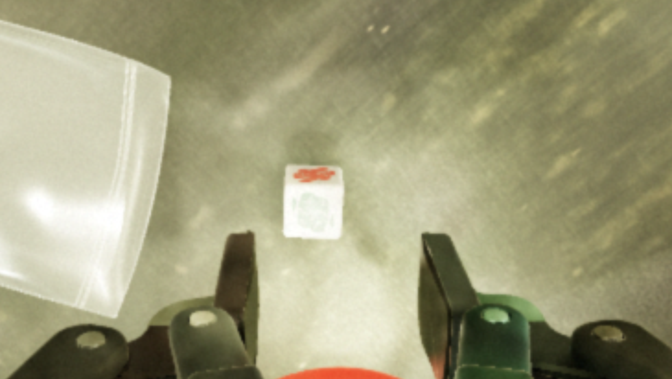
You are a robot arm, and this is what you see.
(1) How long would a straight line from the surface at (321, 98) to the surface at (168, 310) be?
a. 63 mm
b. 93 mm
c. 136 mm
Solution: b.
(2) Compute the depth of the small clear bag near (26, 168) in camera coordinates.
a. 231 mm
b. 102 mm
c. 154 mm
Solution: a.
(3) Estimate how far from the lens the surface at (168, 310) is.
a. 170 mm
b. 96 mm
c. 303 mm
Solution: a.
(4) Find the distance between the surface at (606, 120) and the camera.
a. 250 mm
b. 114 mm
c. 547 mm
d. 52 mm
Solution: a.
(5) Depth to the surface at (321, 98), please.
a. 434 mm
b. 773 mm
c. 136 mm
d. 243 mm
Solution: d.
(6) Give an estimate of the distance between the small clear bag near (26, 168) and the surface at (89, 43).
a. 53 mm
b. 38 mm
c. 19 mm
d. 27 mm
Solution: b.
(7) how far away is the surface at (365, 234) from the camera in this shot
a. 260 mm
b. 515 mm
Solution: a.
